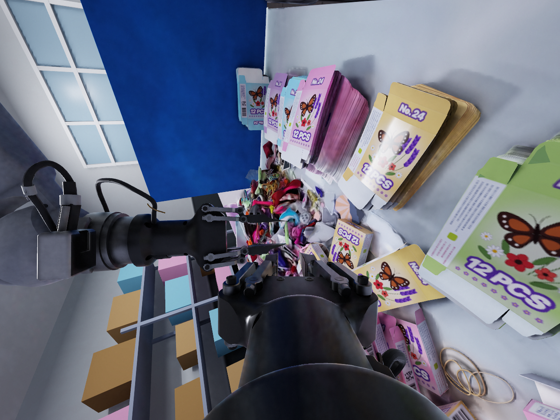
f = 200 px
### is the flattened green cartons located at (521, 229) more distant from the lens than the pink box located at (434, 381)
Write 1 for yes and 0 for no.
0

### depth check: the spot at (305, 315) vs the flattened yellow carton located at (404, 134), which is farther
the flattened yellow carton located at (404, 134)

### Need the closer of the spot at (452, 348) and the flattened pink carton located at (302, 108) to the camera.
the spot at (452, 348)

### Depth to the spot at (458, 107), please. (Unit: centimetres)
approximately 19.2 centimetres

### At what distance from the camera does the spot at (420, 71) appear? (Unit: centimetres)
approximately 22.4 centimetres

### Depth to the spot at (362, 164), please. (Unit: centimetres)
approximately 27.9 centimetres

